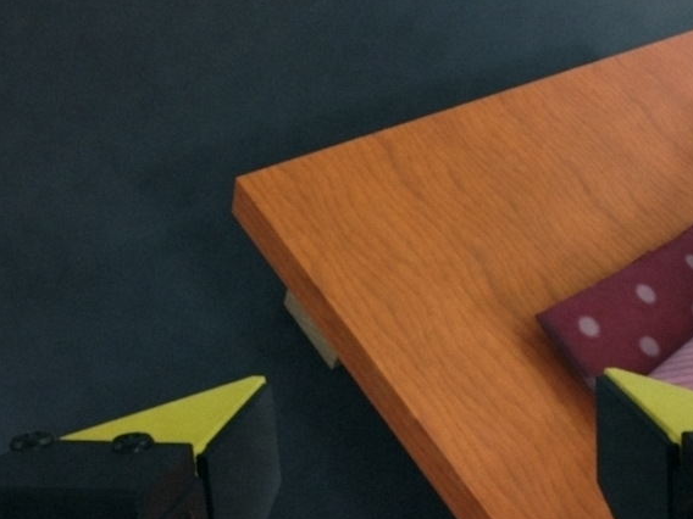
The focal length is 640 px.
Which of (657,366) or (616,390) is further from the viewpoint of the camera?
(657,366)

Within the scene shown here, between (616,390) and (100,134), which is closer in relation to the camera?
(616,390)

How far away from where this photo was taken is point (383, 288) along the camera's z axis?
9.05 inches

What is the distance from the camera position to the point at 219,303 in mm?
301

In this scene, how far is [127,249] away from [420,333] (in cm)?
15.4

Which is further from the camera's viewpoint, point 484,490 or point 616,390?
point 484,490

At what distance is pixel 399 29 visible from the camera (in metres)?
0.461

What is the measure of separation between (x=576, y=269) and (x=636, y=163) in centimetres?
8.8

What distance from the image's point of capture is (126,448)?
71 millimetres

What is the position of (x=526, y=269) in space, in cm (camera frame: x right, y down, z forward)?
(7.2, 0.4, 25.0)

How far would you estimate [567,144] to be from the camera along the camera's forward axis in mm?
303

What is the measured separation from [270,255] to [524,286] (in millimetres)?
98

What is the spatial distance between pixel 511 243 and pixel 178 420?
0.195 meters

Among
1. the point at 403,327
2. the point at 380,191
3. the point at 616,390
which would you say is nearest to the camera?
the point at 616,390

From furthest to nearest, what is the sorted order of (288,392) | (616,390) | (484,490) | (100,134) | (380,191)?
1. (100,134)
2. (288,392)
3. (380,191)
4. (484,490)
5. (616,390)

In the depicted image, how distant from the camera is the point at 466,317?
230mm

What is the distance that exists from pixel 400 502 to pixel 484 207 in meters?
0.128

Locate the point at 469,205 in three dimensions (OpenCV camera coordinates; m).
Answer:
(0.051, -0.022, 0.264)

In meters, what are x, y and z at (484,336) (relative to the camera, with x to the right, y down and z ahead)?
(0.050, 0.028, 0.226)

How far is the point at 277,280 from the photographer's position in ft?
1.033

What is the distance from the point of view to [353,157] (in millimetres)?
265

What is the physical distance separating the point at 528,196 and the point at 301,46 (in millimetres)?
212

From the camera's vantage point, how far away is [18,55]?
365 millimetres
